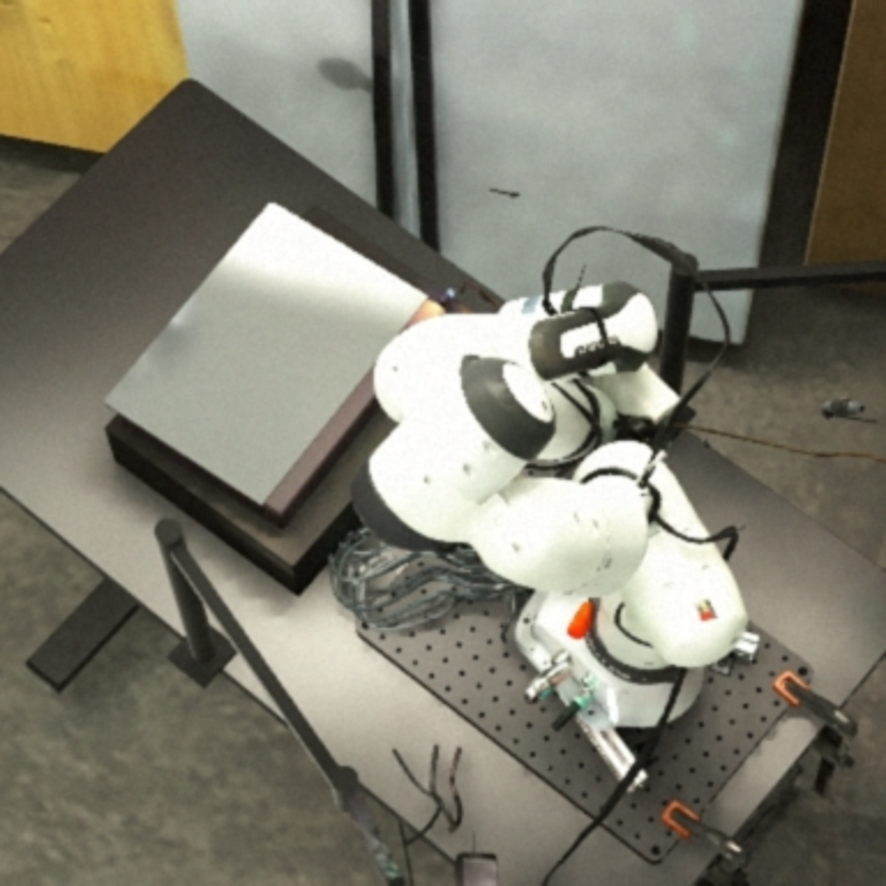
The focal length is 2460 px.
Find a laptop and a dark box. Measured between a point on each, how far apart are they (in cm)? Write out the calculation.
Laptop: pixel (243, 338), depth ≈ 297.5 cm
Dark box: pixel (317, 520), depth ≈ 291.1 cm
Gap across the image ≈ 23.6 cm
Depth gap = 297.5 - 291.1 = 6.4 cm
Total distance = √(gap across the image² + depth gap²) = √(23.6² + 6.4²) = 24.5 cm
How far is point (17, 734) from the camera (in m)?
3.780
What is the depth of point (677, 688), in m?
2.677
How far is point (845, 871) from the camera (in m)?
3.580
